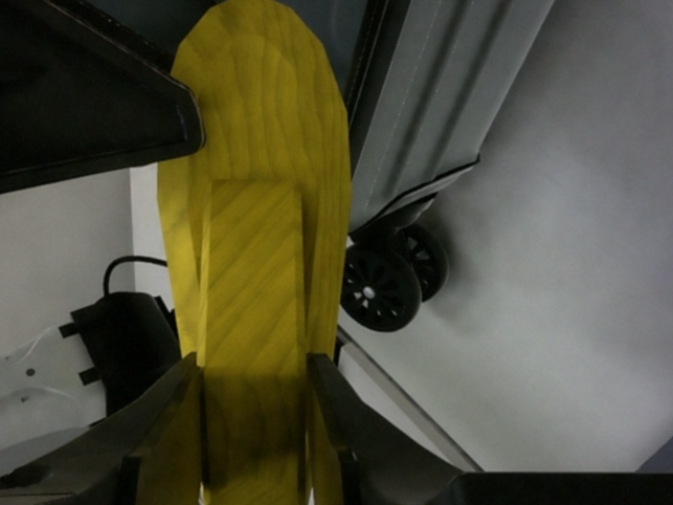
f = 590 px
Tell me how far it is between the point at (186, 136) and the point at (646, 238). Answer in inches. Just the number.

8.3

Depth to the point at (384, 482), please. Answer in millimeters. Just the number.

74

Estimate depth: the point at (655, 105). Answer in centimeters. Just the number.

24.5

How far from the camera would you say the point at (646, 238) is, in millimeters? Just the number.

261

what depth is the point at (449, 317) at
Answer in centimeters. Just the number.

36.2

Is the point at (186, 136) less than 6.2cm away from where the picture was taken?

No

